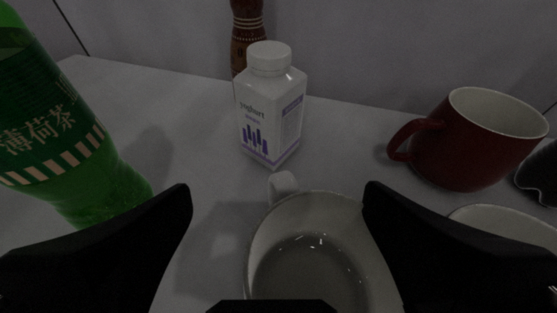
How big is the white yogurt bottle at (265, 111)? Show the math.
Real size ~ 12.7 cm
Edges: (260, 162), (274, 40)
Apparent size = sqrt((274 - 260)**2 + (162 - 40)**2) = 123 px
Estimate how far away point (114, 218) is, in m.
0.082
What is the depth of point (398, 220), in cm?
9.1
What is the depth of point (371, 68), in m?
0.305
